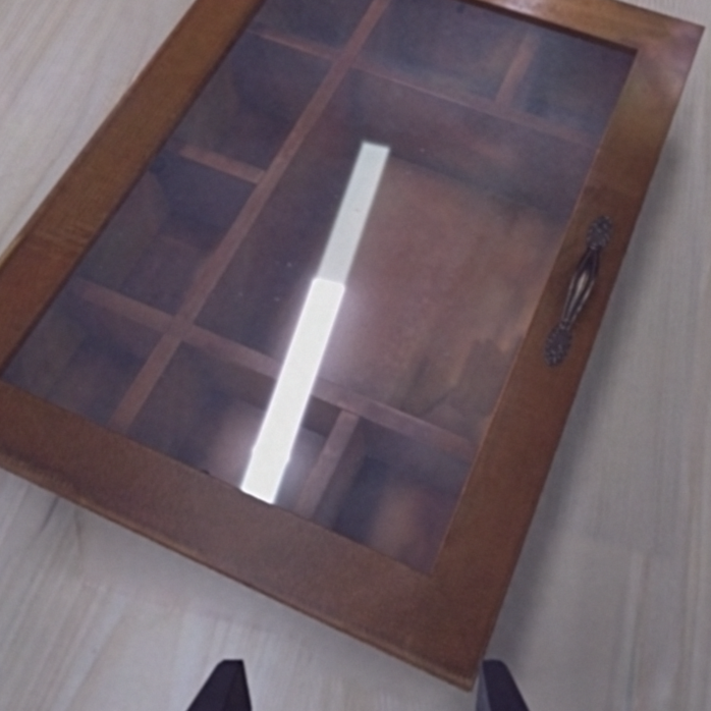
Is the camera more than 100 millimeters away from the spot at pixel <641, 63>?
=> yes
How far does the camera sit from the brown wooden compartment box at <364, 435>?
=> Roughly 221 millimeters from the viewpoint.
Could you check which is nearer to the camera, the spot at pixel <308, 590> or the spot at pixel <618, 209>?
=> That's the spot at pixel <308, 590>.
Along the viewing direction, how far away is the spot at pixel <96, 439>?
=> Depth: 221 millimeters.
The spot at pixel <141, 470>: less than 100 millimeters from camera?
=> no
